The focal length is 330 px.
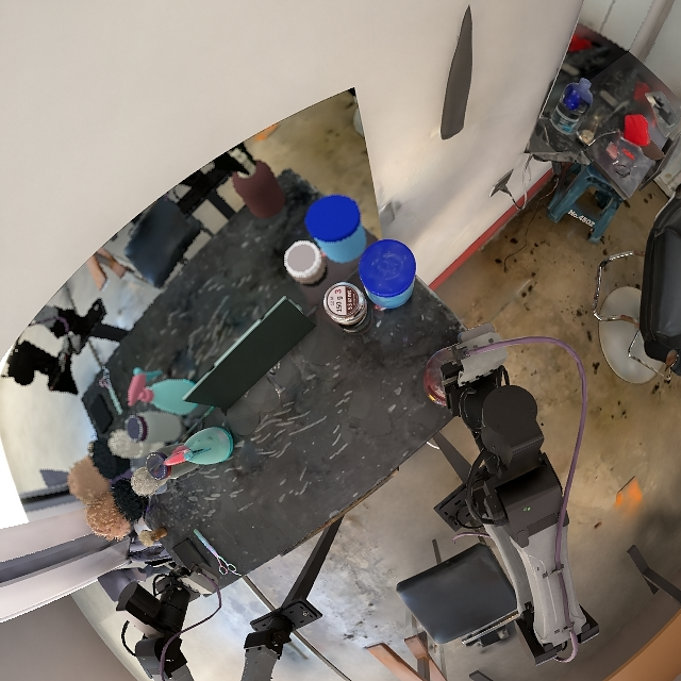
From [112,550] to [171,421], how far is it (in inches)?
20.08

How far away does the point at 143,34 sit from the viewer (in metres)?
0.126

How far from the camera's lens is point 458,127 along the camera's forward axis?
486 millimetres

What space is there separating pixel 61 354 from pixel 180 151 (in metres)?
0.264

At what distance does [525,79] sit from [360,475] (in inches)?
38.72

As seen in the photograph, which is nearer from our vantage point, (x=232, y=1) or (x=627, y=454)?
(x=232, y=1)

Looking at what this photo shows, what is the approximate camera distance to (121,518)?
617mm

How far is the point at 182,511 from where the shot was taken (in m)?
0.753

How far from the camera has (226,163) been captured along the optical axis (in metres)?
0.284

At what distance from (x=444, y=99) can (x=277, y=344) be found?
573mm

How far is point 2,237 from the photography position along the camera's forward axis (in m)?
0.153

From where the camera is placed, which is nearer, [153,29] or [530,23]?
[153,29]

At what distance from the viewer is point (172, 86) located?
17.9 cm

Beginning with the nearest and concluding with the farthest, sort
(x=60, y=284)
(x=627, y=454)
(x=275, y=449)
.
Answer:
(x=60, y=284)
(x=275, y=449)
(x=627, y=454)

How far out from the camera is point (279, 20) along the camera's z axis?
0.591 feet

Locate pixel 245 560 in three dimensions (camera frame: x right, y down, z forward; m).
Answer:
(-0.247, 0.570, 0.708)

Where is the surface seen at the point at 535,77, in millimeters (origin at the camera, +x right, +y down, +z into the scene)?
(469, -632, 521)
